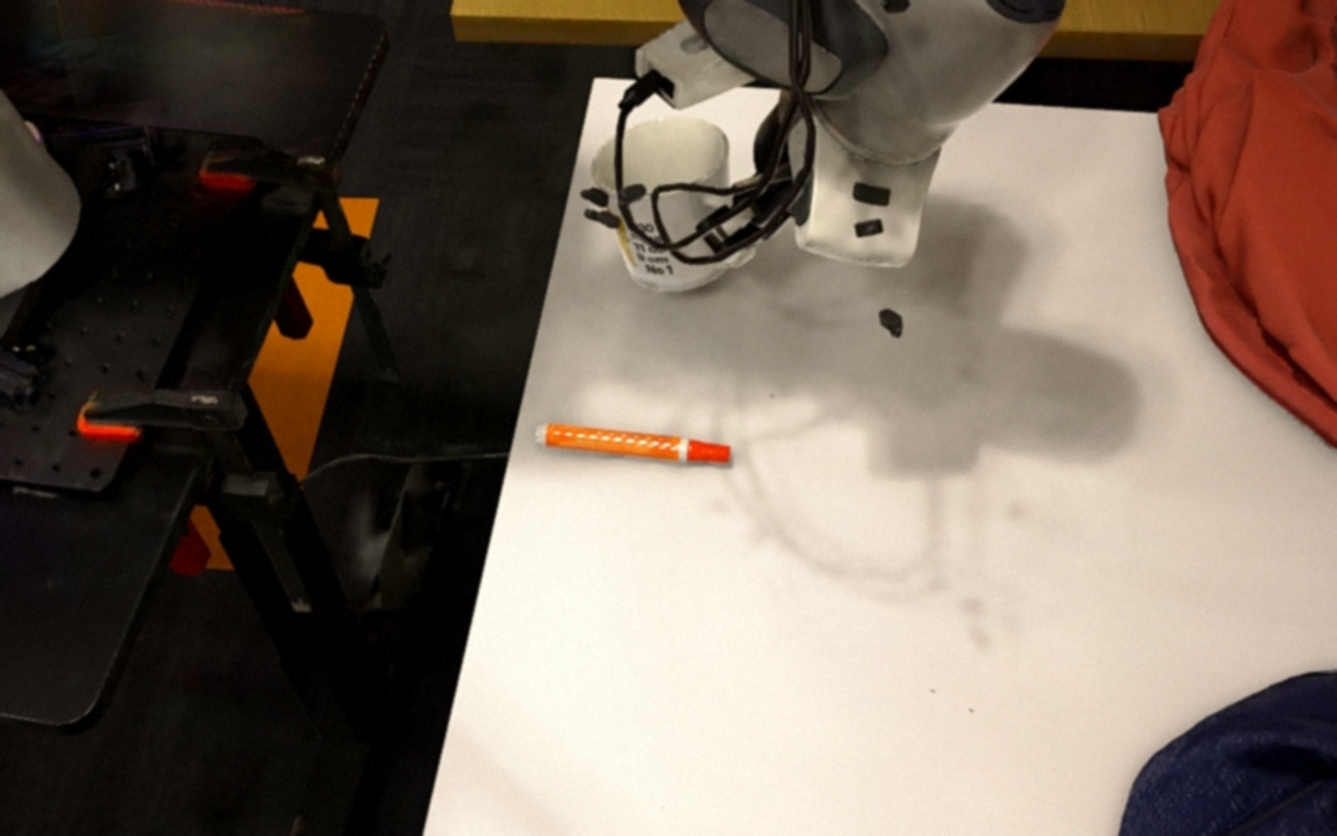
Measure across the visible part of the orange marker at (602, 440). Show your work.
True size: about 10.3 cm
Edges: (536, 433), (687, 450)
Apparent size = sqrt((687 - 536)^2 + (450 - 433)^2) = 152 px
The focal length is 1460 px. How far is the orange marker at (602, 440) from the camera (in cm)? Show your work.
Distance = focal length * true size / apparent size = 1460 * 10.3 / 152 = 98.9 cm
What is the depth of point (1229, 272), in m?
1.02
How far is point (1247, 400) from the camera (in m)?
0.99
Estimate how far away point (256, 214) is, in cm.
103.3
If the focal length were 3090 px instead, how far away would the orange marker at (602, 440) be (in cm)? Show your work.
Distance = focal length * true size / apparent size = 3090 * 10.3 / 152 = 209.4 cm
